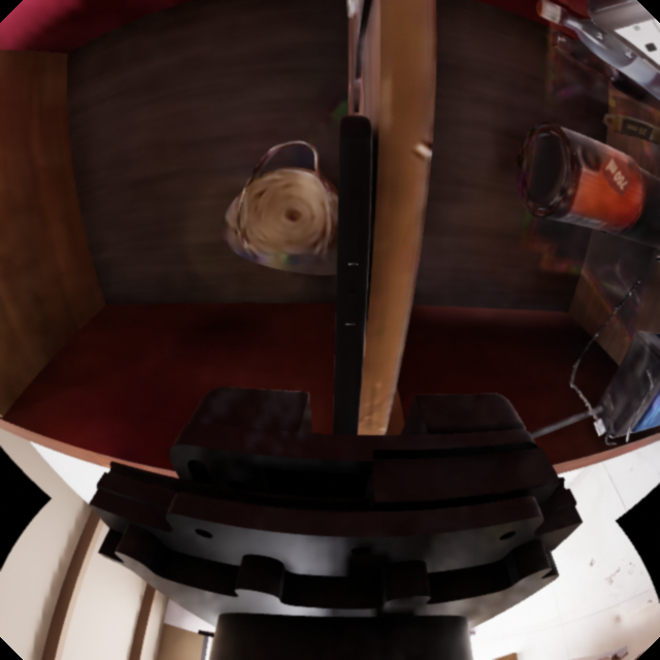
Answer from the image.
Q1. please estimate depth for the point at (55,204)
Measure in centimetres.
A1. 31.7 centimetres

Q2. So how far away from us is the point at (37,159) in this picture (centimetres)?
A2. 25.6 centimetres

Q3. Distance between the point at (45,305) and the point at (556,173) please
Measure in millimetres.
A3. 653 millimetres

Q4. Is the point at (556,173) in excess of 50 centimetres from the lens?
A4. no

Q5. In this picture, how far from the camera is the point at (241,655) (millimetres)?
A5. 29 millimetres

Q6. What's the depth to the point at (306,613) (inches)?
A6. 1.3 inches

